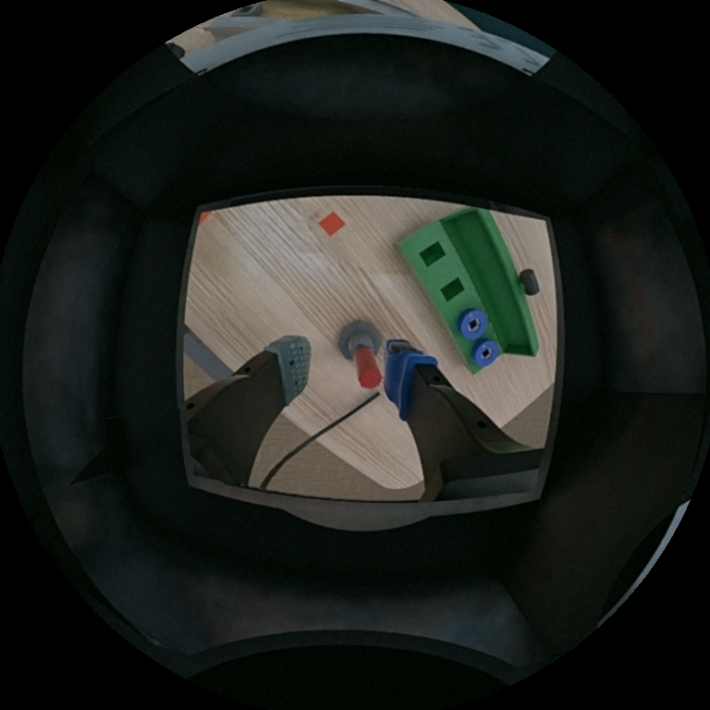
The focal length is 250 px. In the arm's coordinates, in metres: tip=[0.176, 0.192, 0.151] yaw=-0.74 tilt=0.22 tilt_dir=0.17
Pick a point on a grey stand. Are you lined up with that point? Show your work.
Grey stand: at (360, 336)
Spot straight below the gripper: (338, 293)
Gap right in the picture ≈ 0.022 m
Gap up in the picture ≈ -0.040 m
Picture right, in the arm's axes = (cos(yaw), sin(yaw)) = (cos(-0.74), sin(-0.74)) = (0.738, -0.674)
Picture up, in the arm's axes = (-sin(yaw), cos(yaw)) = (0.674, 0.738)
Move = gap right · picture right + gap up · picture up = 0.022 · (0.738, -0.674) + (-0.040) · (0.674, 0.738) = (-0.011, -0.044) m
Target = tip + move = (0.176, 0.192) + (-0.011, -0.044) = (0.165, 0.148) m
Distance to move = √((-0.011)² + (-0.044)²) = 0.045 m
Lined up (within 0.02 m)? 0.045 ≥ 0.02, so no
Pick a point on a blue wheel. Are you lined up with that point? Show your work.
Blue wheel: at (471, 321)
Spot straight below the gripper: (338, 293)
Gap right in the picture ≈ 0.139 m
Gap up in the picture ≈ -0.018 m
Picture right, in the arm's axes = (cos(yaw), sin(yaw)) = (cos(-0.74), sin(-0.74)) = (0.738, -0.674)
Picture up, in the arm's axes = (-sin(yaw), cos(yaw)) = (0.674, 0.738)
Move = gap right · picture right + gap up · picture up = 0.139 · (0.738, -0.674) + (-0.018) · (0.674, 0.738) = (0.090, -0.107) m
Target = tip + move = (0.176, 0.192) + (0.090, -0.107) = (0.266, 0.085) m
Distance to move = √(0.090² + (-0.107)²) = 0.140 m
Lined up (within 0.02 m)? 0.140 ≥ 0.02, so no
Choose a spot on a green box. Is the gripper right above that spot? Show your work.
Green box: at (511, 306)
Spot straight below the gripper: (338, 293)
Gap right in the picture ≈ 0.181 m
Gap up in the picture ≈ 0.005 m, ignoring height (the point only appears below the landing spot because of the viewpoint)
Picture right, in the arm's axes = (cos(yaw), sin(yaw)) = (cos(-0.74), sin(-0.74)) = (0.738, -0.674)
Picture up, in the arm's axes = (-sin(yaw), cos(yaw)) = (0.674, 0.738)
Move = gap right · picture right + gap up · picture up = 0.181 · (0.738, -0.674) + 0.005 · (0.674, 0.738) = (0.137, -0.118) m
Target = tip + move = (0.176, 0.192) + (0.137, -0.118) = (0.313, 0.074) m
Distance to move = √(0.137² + (-0.118)²) = 0.181 m
Lined up (within 0.02 m)? 0.181 ≥ 0.02, so no
